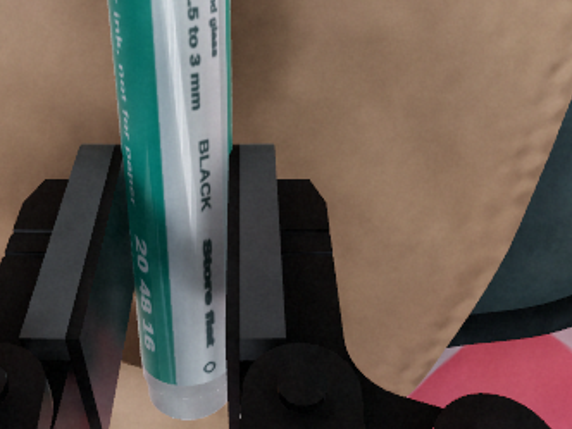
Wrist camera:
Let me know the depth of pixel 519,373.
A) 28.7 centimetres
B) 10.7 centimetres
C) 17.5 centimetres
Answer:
C)
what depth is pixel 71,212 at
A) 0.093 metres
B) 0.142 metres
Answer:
A)
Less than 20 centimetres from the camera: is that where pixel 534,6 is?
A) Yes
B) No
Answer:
A)
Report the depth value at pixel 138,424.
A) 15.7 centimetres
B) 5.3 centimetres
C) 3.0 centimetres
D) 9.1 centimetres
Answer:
A)
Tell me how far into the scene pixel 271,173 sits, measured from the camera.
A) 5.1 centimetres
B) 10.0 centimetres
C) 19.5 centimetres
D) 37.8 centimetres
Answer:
B)
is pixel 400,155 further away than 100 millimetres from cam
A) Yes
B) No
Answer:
A)
